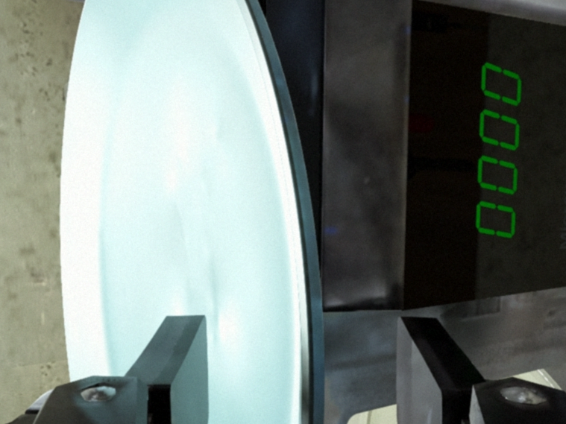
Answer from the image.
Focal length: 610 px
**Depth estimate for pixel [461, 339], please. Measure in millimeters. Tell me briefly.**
Pixel [461, 339] sits about 205 mm away.

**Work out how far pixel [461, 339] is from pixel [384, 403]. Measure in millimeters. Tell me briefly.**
It's about 36 mm.

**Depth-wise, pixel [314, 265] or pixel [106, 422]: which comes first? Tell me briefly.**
Pixel [106, 422] is nearer the lens.

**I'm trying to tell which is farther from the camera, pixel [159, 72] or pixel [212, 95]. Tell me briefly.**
Pixel [159, 72], it's more distant.

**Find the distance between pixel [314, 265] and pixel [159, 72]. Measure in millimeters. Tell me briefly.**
They're about 131 mm apart.

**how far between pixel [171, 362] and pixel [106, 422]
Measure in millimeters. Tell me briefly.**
26 mm or so.

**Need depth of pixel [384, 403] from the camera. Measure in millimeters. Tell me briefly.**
Maybe 191 mm.

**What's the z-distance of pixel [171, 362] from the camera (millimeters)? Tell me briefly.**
Its depth is about 88 mm.

